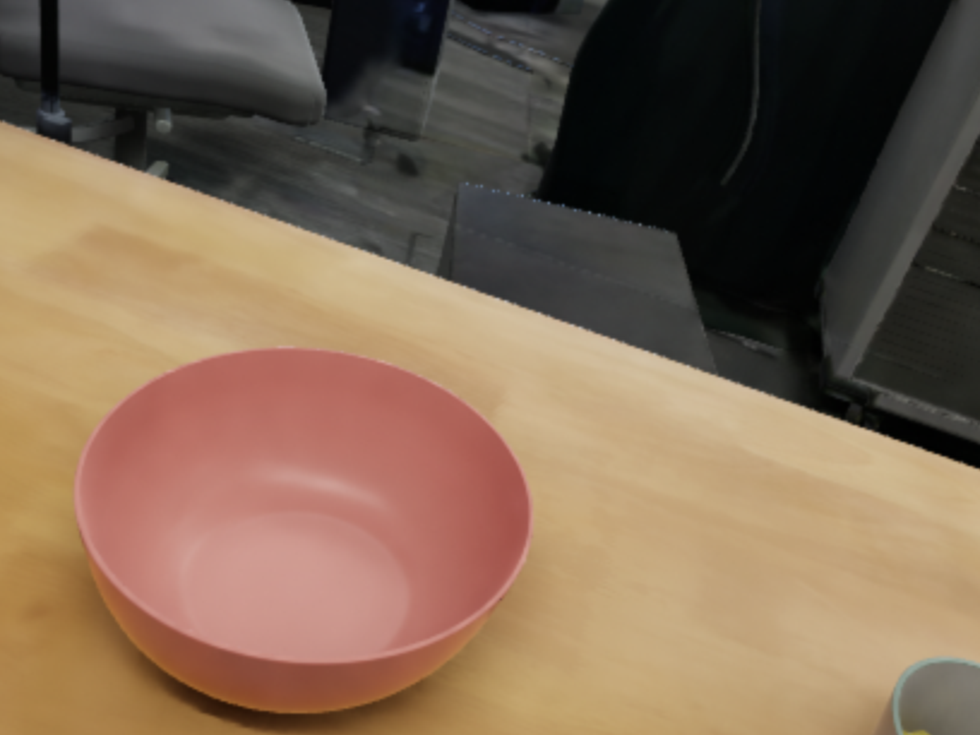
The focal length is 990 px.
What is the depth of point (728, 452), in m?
0.586
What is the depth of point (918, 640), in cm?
49.9
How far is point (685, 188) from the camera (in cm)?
213.3
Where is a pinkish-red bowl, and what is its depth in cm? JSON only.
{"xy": [349, 498], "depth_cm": 46.0}
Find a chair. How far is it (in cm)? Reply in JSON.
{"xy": [205, 63], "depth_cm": 139.0}
